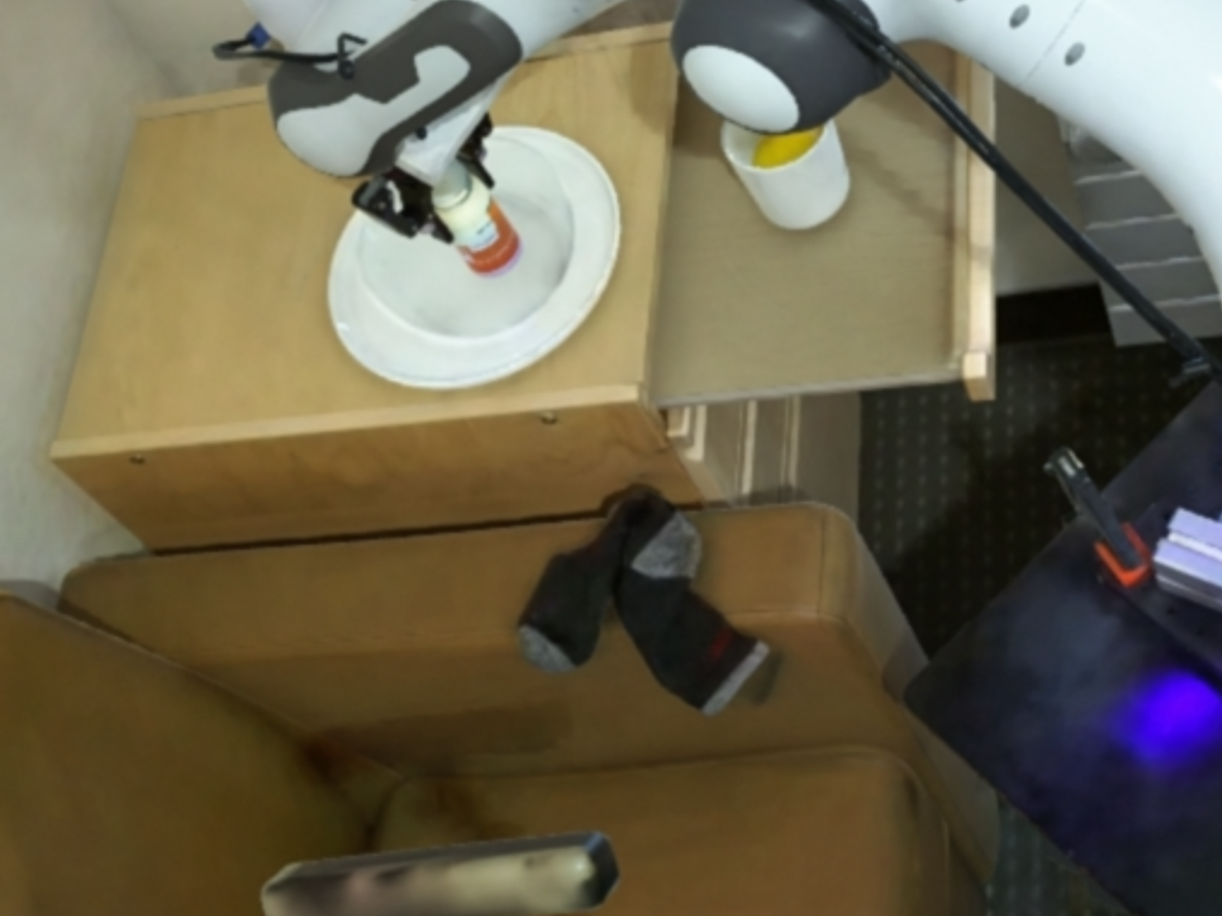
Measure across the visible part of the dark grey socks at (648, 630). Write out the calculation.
Physical size ~ 17.1 cm
Edges: (568, 549), (723, 705)
Apparent size = sqrt((723 - 568)**2 + (705 - 549)**2) = 220 px
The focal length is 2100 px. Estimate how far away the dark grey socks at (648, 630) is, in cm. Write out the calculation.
Distance from the camera = focal length * physical size / apparent size = 2100 * 17.1 / 220 = 163.2 cm
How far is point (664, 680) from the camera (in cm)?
159.1
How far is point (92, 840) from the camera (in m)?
1.609
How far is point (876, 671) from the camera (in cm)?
165.6
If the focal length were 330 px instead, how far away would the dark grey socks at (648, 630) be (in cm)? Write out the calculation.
Distance from the camera = focal length * physical size / apparent size = 330 * 17.1 / 220 = 25.7 cm
